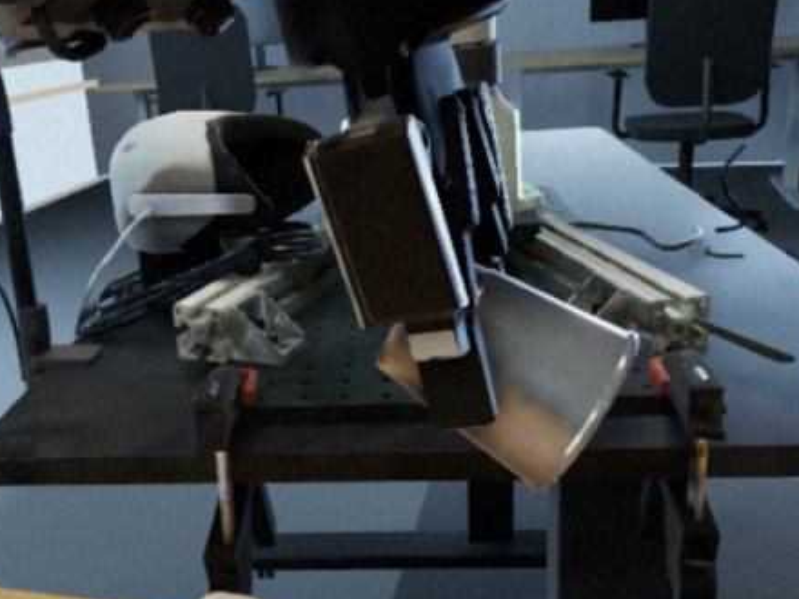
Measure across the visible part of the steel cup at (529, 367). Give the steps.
Actual span ≈ 5.8 cm
Edge pixels: (490, 455), (560, 299)
Span in pixels = √((560 - 490)² + (455 - 299)²) = 171 px
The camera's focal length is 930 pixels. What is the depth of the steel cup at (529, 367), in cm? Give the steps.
Depth = focal length · actual span / span in pixels = 930 · 5.8 / 171 = 31.5 cm
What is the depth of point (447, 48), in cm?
32.1
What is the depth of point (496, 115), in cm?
75.3
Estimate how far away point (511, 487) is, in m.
1.64
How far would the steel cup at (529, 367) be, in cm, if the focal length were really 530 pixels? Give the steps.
Depth = focal length · actual span / span in pixels = 530 · 5.8 / 171 = 18.0 cm
